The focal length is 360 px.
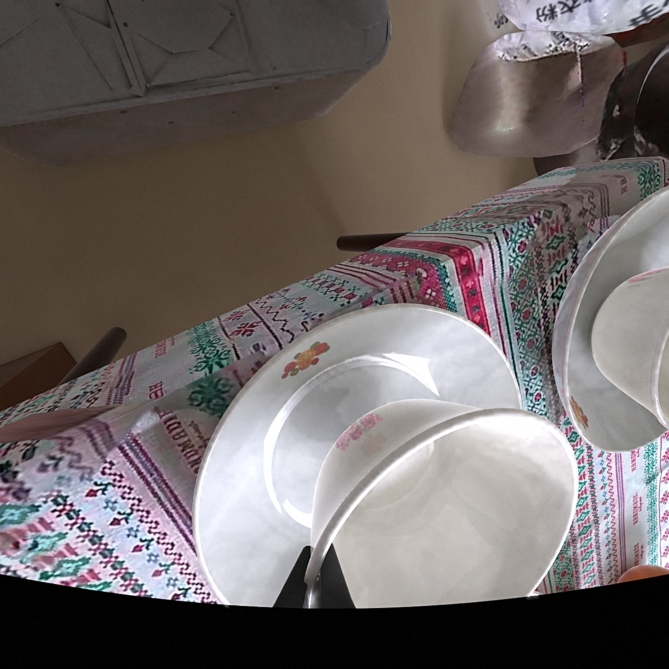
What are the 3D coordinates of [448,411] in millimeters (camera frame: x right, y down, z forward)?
(38, 25, 118)

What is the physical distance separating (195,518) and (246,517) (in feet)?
0.126

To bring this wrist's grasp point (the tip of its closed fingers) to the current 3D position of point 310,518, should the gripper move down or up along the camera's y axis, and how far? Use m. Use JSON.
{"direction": "down", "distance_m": 0.025}

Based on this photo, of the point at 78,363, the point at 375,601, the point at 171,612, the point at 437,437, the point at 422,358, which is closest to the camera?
the point at 171,612

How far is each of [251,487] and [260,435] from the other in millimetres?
28

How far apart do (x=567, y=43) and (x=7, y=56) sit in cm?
80.4

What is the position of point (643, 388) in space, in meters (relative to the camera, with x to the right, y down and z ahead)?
(0.175, 0.030, 0.203)

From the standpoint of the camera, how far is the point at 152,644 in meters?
0.018

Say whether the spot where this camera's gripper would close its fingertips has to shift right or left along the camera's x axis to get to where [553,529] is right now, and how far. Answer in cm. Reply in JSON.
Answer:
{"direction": "right", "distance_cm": 9.3}

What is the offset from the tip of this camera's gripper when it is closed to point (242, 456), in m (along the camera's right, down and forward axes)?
(-0.037, -0.022, 0.040)

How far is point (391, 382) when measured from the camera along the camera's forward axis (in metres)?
0.197

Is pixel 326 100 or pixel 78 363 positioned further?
pixel 326 100

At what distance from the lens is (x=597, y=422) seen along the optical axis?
10.08 inches

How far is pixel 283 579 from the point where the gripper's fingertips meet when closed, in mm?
80

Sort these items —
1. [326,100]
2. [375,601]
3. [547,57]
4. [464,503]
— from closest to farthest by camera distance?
[375,601]
[464,503]
[326,100]
[547,57]

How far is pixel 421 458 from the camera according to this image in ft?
0.564

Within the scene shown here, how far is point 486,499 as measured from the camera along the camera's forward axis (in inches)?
6.39

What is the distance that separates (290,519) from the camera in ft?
0.635

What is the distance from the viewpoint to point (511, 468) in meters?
0.150

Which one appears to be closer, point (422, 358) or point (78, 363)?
point (422, 358)

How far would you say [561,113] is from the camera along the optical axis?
679 millimetres

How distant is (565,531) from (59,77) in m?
0.524

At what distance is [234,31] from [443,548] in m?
0.508

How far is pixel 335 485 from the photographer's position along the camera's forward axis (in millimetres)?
115

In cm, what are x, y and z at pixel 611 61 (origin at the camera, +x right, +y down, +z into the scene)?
(48.0, -47.4, 62.1)

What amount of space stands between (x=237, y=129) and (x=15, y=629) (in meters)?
0.652

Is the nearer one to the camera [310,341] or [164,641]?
[164,641]
